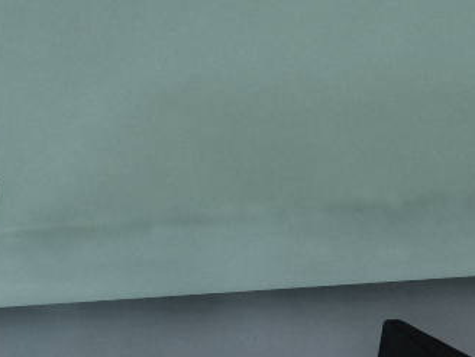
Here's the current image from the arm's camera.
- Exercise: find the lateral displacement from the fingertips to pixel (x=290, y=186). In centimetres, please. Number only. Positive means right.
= 3.1
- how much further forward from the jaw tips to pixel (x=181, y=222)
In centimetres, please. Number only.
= 2.2
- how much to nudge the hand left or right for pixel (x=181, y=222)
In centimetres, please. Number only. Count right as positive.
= 0.8
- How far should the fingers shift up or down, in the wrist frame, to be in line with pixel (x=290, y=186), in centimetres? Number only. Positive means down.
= -2.4
